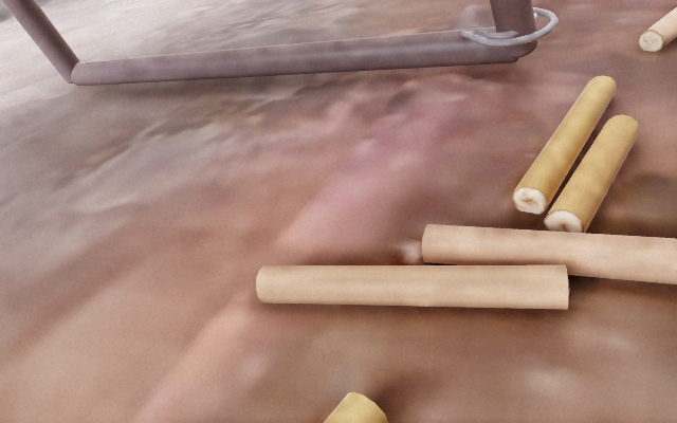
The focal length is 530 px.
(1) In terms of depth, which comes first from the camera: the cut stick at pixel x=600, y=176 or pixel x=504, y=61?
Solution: Between the cut stick at pixel x=600, y=176 and pixel x=504, y=61, the one closer to the camera is the cut stick at pixel x=600, y=176.
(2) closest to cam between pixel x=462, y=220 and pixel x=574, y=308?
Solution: Depth-wise, of pixel x=462, y=220 and pixel x=574, y=308, the nearer is pixel x=574, y=308.
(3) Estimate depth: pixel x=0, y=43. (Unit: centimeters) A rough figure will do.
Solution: From the viewpoint of this photo, pixel x=0, y=43 is 70 cm away.
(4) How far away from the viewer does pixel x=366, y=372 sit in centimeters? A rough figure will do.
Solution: The range from the camera to pixel x=366, y=372 is 13 cm.
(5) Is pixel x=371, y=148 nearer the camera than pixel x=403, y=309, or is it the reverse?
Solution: Comparing pixel x=371, y=148 and pixel x=403, y=309, the smaller distance from the camera belongs to pixel x=403, y=309.
